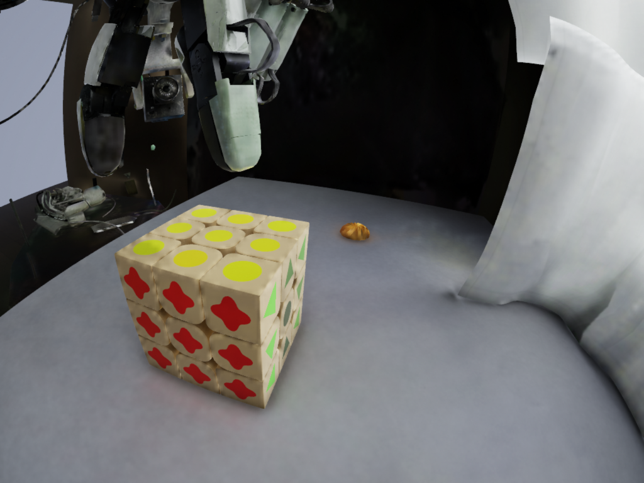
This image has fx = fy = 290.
Depth comparison of the point at (258,147) and the puzzle cube near (232,267): the farther is the puzzle cube near (232,267).
The point at (118,135) sits 5.5 inches from the camera.
Between the white curtain near (577,238) and the point at (170,215), the object deeper in the scene is the point at (170,215).
The distance between the lens and the point at (303,351) is 7.9 inches.
Taking depth into account, the white curtain near (577,238) and the puzzle cube near (232,267) are 11.6 inches apart.
The distance from the camera to the point at (136,60) exceeds that to the point at (205,9) by 2.4 inches.
